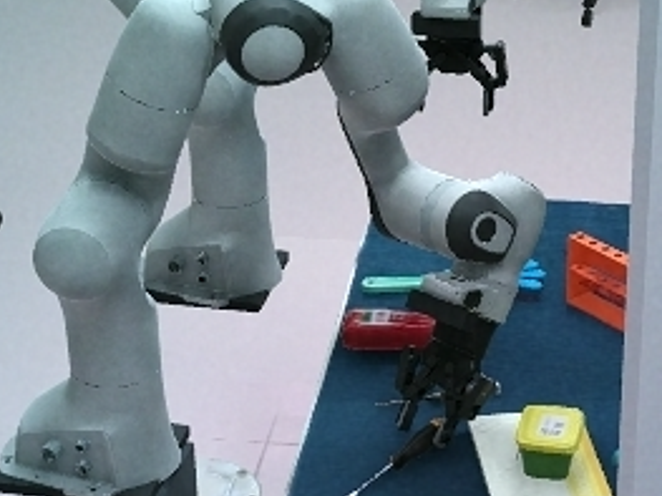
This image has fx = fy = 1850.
The orange holder located at (577,278) from the yellow lidded small box located at (534,436), distance?
a: 0.1 metres b: 0.5 metres c: 0.3 metres d: 0.2 metres
b
The spot at pixel (547,222) from the spot at pixel (386,217), distance?
a: 0.5 metres b: 0.7 metres
b
The spot at pixel (187,114) from the spot at pixel (356,86), distance?
a: 0.2 metres b: 0.4 metres c: 0.9 metres d: 2.0 metres
a
The spot at pixel (288,6) from the spot at pixel (315,411), distance?
a: 0.7 metres b: 1.2 metres
a
ok so the yellow lidded small box located at (534,436) and the orange holder located at (577,278), which one is further away from the camera in this shot
a: the orange holder b: the yellow lidded small box
a
Between the spot at pixel (356,86) and the spot at pixel (315,411), which is at greater depth?
a: the spot at pixel (315,411) b: the spot at pixel (356,86)
a
Identify whichever of the spot at pixel (547,222) and the spot at pixel (187,114) lies farther from the camera.
a: the spot at pixel (547,222) b: the spot at pixel (187,114)
a
For the spot at pixel (386,217) and the spot at pixel (288,6), which is farther from the camera?
a: the spot at pixel (386,217) b: the spot at pixel (288,6)
a
